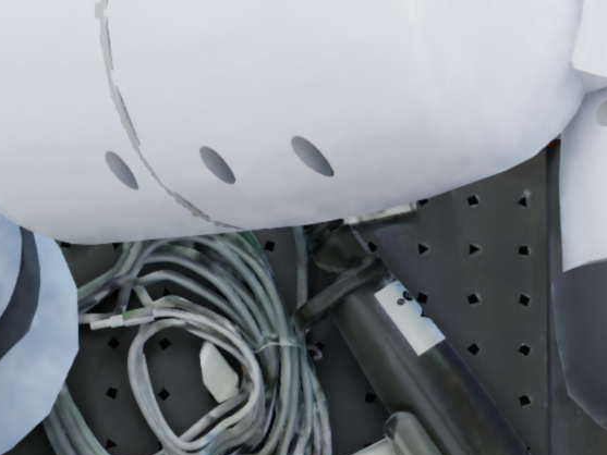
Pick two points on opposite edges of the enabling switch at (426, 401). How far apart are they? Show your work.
Actual span ≈ 5.1 cm
Endpoints: (383, 432), (471, 371)
Span in the image = √((471 − 383)² + (432 − 371)²) = 107 px
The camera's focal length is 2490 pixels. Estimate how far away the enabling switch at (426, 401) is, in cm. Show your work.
Distance from the camera = focal length × actual span ÷ span in the image = 2490 × 5.1 ÷ 107 = 118.7 cm
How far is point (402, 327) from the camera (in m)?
1.179
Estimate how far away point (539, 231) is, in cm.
124.1
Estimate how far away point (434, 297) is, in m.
1.233
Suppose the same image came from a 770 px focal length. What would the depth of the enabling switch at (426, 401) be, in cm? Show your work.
Distance from the camera = focal length × actual span ÷ span in the image = 770 × 5.1 ÷ 107 = 36.7 cm
